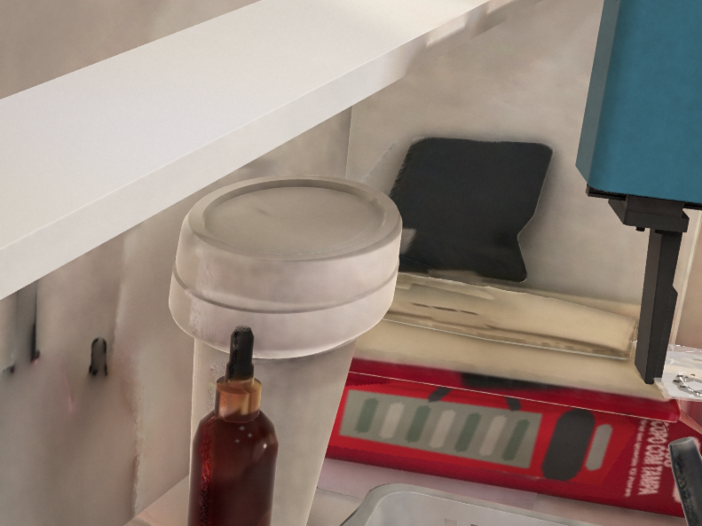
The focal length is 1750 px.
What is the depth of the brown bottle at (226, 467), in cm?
88.5
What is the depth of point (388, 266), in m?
0.969
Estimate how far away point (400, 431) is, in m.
1.112
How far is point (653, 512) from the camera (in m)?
1.103
